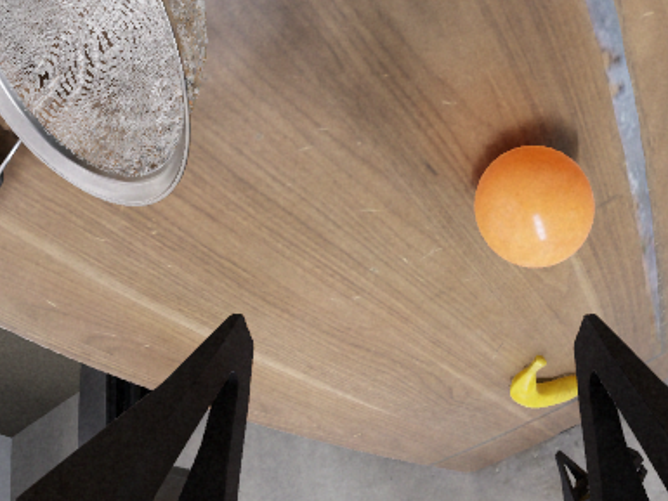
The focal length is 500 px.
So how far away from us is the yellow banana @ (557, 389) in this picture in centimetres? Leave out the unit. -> 62.7
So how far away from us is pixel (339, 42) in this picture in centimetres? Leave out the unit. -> 22.6
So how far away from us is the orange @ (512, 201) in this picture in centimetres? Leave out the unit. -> 25.9
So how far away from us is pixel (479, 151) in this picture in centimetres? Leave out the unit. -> 29.6
